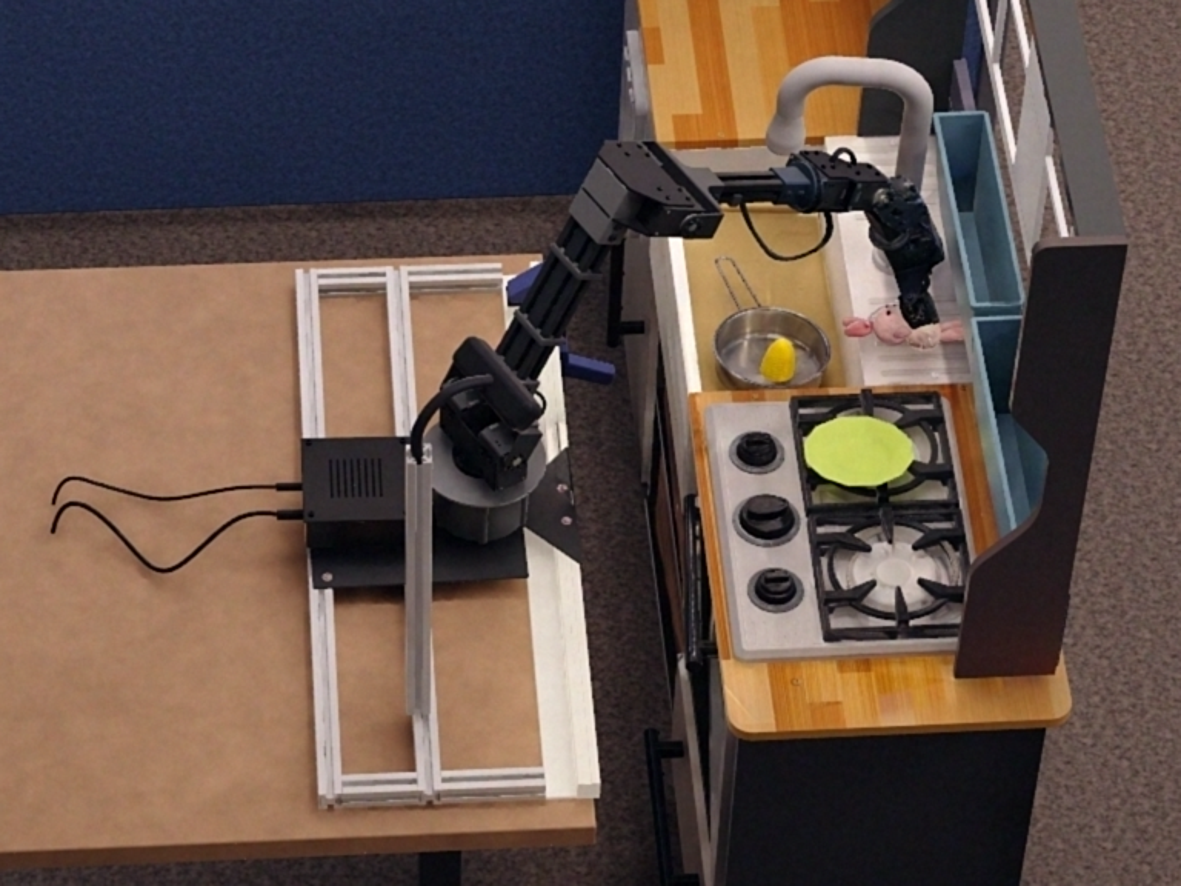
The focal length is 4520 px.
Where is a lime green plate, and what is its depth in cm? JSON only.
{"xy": [880, 445], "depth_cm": 396.9}
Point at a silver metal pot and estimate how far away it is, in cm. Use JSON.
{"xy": [743, 331], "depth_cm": 421.4}
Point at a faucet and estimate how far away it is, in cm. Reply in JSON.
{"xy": [901, 79], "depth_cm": 398.6}
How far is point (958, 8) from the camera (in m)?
4.16
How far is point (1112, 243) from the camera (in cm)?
345.7
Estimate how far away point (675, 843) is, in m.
4.38
